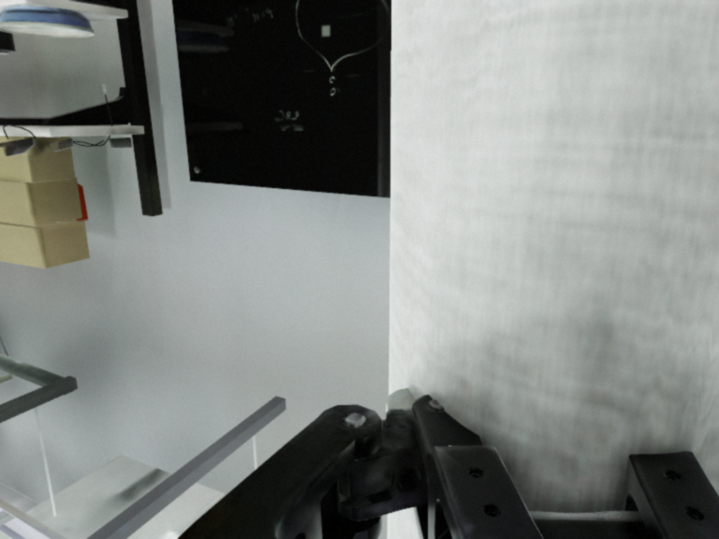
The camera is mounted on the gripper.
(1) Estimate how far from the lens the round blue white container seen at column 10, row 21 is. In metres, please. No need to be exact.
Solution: Approx. 1.46m
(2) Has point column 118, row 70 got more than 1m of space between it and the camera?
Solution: Yes
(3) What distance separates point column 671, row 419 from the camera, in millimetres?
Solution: Approx. 93mm
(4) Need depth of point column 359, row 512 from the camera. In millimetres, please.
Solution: Approx. 117mm
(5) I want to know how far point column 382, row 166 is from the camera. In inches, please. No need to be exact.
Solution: Approx. 56in
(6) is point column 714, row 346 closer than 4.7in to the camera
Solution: Yes
